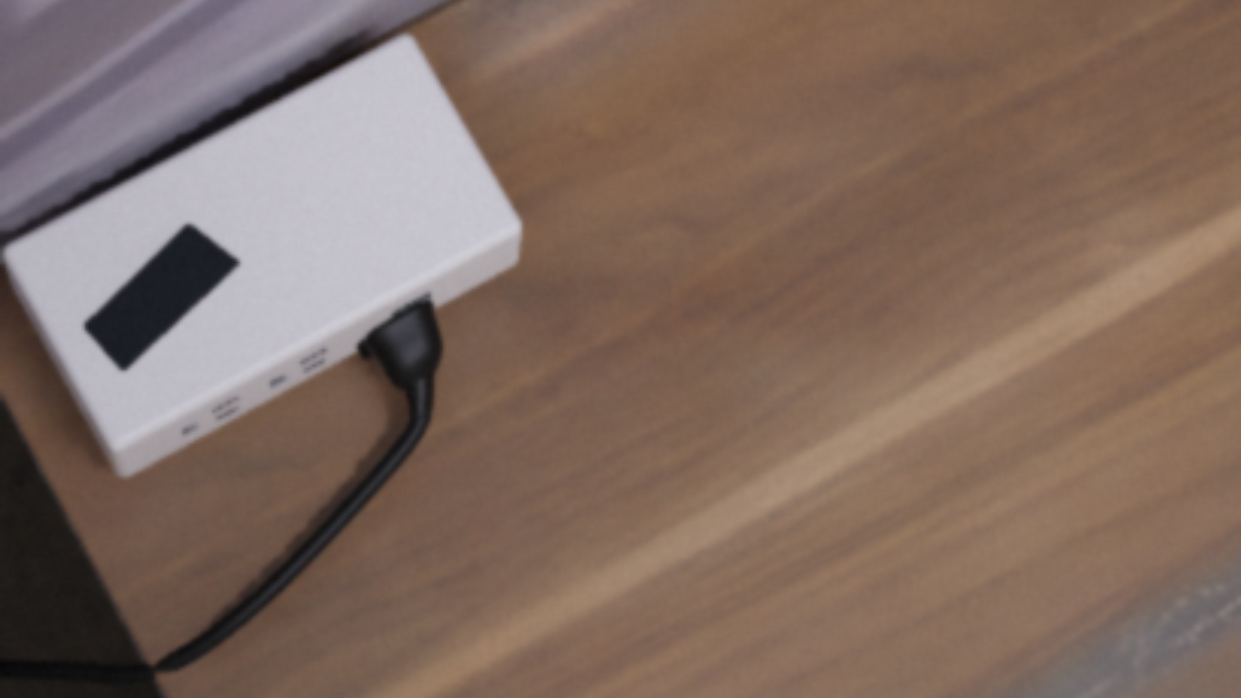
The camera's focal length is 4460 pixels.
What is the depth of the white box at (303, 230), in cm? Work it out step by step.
Real size ≈ 14.0 cm
Edge pixels: (56, 366), (472, 138)
Size in pixels = √((472 − 56)² + (366 − 138)²) = 474 px
Depth = focal length × real size / size in pixels = 4460 × 14.0 / 474 = 131.7 cm
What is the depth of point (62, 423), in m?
1.350
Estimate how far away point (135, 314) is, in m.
1.313
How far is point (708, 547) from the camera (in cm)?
135.8
